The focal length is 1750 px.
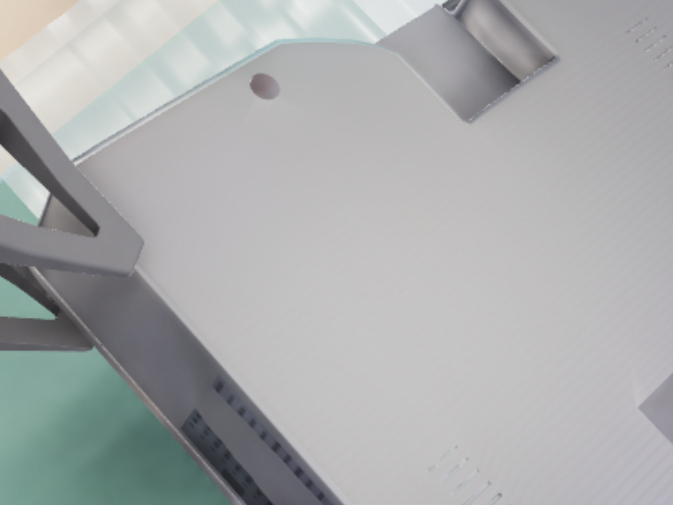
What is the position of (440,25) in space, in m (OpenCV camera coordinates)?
(0.040, -0.088, 0.685)

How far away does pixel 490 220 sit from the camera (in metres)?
0.613

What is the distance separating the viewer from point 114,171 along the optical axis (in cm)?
56.4

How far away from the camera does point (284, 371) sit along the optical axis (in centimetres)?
54.9

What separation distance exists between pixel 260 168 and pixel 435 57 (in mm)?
117

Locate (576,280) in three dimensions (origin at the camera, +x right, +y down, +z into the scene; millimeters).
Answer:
(84, 10, 614)

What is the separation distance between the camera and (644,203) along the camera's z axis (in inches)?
25.47

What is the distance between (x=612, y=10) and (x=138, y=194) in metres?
0.233

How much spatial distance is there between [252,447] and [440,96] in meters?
0.158

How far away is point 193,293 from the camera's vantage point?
21.72 inches

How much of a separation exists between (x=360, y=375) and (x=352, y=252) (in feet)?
0.151

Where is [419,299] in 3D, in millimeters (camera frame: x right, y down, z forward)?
(28, 16, 583)

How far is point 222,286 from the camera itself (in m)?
0.557

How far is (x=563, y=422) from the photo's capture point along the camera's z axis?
57.9 centimetres

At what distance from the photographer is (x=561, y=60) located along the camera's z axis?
0.671 meters

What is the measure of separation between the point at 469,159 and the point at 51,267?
166 millimetres

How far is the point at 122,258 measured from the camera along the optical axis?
0.544 metres
